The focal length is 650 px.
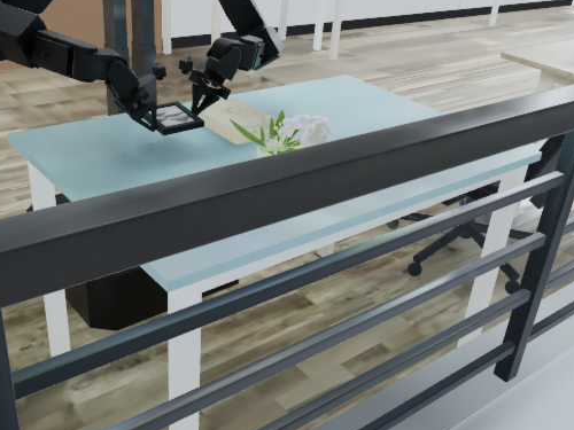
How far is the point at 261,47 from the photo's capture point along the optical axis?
1.747 meters

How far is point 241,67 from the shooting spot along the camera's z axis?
5.477ft

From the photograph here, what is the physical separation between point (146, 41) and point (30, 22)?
0.617 metres

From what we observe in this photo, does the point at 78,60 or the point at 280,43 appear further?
the point at 280,43

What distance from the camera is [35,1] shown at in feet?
5.217

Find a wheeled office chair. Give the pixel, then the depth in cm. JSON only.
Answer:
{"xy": [465, 229], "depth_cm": 270.3}

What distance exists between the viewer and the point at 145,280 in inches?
82.19

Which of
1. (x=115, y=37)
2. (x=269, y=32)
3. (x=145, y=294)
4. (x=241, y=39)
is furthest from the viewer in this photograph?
(x=145, y=294)

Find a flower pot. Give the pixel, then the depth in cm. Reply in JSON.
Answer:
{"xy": [274, 146], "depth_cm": 147.0}

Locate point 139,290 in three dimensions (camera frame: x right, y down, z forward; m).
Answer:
(-0.471, 0.242, 2.090)

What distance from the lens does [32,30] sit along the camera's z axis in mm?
1457

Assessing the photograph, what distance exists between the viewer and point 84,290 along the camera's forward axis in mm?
2052

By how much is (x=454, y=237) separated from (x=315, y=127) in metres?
1.374

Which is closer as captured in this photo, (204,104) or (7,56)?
(7,56)

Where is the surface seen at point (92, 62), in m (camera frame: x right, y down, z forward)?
(-0.427, -0.335, 1.434)

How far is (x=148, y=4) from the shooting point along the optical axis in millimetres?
1991

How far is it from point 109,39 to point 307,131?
869 millimetres

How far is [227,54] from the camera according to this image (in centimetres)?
161.7

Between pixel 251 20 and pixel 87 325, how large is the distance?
109.3 centimetres
